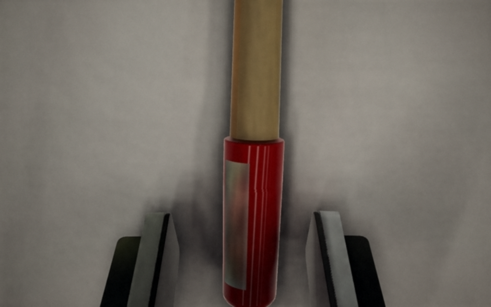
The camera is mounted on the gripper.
Prompt: Looking at this frame, should the TCP go left to align with point 72,68?
Response: Yes.

Prompt: Looking at this frame, should the TCP go left to align with point 135,99?
Response: Yes.

Prompt: Looking at this frame, should the TCP go left to align with point 376,174?
Response: No.

Prompt: Along the approach direction, how far is point 135,99 past the fingertips, in cm? Leave out the unit.
Response: 2.5

Prompt: find the forward offset of point 376,174 from the fingertips along the gripper's pointing direction
Give it in cm. Leave out the unit.
Response: 1.2

Prompt: How far forward until the jaws are level with point 72,68, in cm? Leave out the unit.
Response: 3.0

